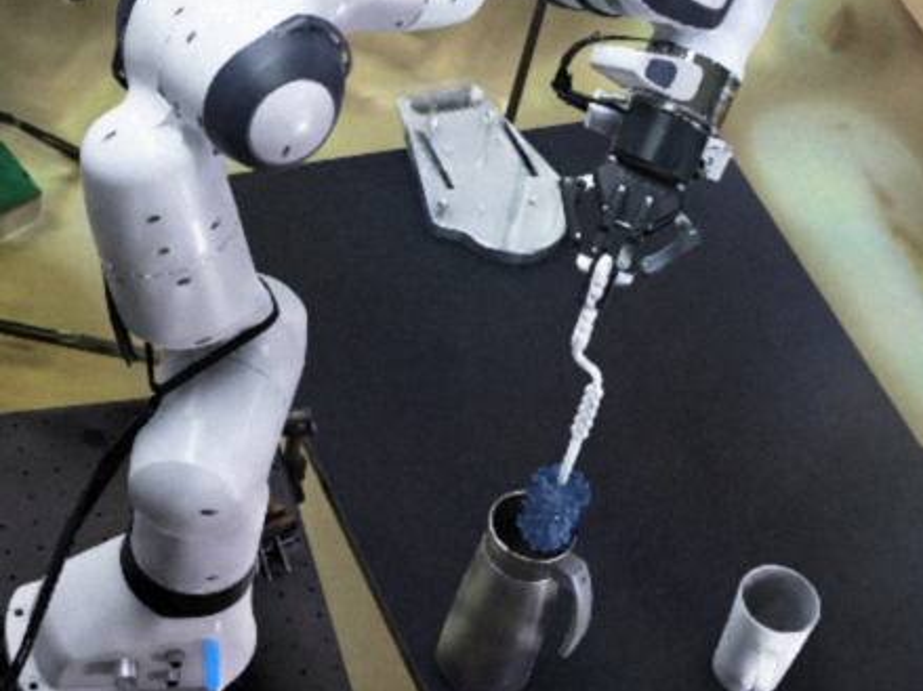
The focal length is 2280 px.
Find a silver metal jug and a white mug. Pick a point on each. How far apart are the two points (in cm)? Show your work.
Silver metal jug: pixel (476, 647), depth ~ 219.7 cm
White mug: pixel (757, 660), depth ~ 228.9 cm
Offset in the image plane ~ 27.6 cm
Depth offset = 228.9 - 219.7 = 9.2 cm
Total distance = sqrt(offset in the image plane**2 + depth offset**2) = sqrt(27.6**2 + 9.2**2) = 29.1 cm
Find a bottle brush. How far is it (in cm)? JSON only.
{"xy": [554, 532], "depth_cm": 208.4}
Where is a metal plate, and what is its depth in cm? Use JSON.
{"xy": [522, 221], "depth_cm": 270.4}
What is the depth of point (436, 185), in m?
2.707
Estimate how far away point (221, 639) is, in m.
2.027
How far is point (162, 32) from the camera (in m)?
1.670
